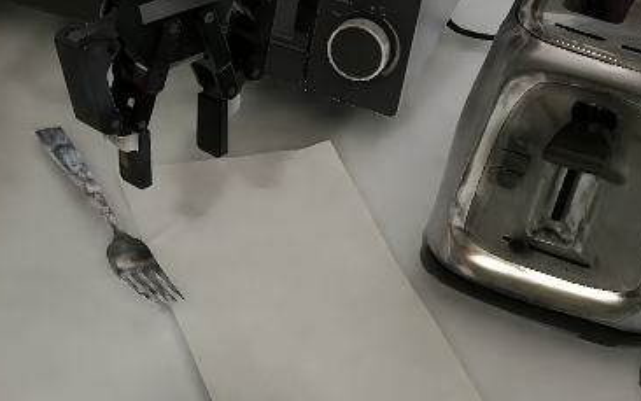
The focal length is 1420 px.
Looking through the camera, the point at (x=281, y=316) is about 84 cm away.
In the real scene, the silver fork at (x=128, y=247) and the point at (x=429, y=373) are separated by 20 cm, point to point.
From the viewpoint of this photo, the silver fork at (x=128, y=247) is 87 cm away.
